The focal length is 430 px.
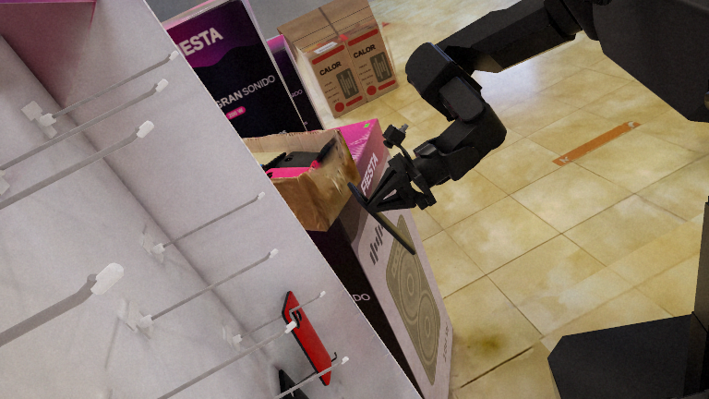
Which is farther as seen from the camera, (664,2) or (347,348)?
(347,348)

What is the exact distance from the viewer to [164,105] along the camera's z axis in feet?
1.906

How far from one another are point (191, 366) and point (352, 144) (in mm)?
710

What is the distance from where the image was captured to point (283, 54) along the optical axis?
2.302 metres

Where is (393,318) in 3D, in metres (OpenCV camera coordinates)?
(0.101, 0.307, 1.112)

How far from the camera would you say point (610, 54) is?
1.871 feet

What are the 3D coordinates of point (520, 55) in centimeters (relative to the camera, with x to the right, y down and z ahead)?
(28.8, -24.9, 74.7)

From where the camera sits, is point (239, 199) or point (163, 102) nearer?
point (163, 102)

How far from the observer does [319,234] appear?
0.933m

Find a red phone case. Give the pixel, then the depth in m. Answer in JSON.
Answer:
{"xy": [313, 346], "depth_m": 0.744}

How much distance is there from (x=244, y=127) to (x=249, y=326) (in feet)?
2.834

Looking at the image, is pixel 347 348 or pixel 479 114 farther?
pixel 347 348

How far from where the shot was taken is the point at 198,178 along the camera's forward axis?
640mm

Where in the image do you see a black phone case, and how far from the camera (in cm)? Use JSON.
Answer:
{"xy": [379, 215], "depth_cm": 75.3}

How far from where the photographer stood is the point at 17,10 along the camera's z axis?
491 millimetres

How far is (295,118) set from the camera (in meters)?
1.518

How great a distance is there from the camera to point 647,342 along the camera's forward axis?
1.171 meters

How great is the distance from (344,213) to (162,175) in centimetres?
39.8

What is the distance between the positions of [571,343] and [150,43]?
128.5 cm
